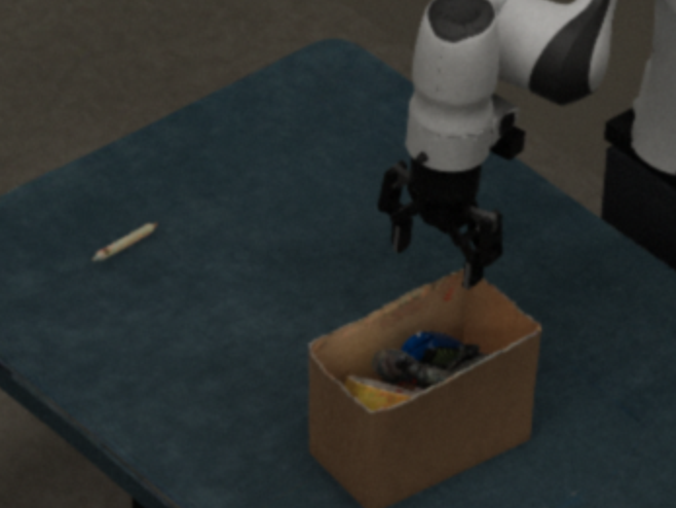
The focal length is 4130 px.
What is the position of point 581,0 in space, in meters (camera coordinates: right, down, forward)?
(0.253, -0.263, 4.282)

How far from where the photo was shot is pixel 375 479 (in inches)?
175.46

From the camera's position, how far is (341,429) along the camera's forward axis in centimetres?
446.4

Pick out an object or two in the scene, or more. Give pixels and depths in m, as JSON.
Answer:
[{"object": "brown cardboard box", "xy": [417, 431], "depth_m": 4.451}]

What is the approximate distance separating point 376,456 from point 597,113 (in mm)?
1928

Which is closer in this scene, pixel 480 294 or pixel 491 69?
pixel 491 69

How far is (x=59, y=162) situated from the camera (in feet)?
20.207

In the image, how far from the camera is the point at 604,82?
634.1cm

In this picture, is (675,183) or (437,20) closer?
(437,20)

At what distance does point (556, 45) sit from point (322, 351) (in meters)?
0.461

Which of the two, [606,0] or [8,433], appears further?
[8,433]

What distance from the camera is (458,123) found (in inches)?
167.57

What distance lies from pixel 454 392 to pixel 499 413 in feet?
0.318

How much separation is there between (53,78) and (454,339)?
1.870 m

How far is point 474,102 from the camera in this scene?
4.241 metres

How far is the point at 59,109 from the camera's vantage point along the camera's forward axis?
625.7 centimetres

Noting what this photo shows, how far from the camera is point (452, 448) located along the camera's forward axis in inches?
177.60

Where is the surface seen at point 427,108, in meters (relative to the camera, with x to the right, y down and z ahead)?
(0.092, -0.151, 4.258)
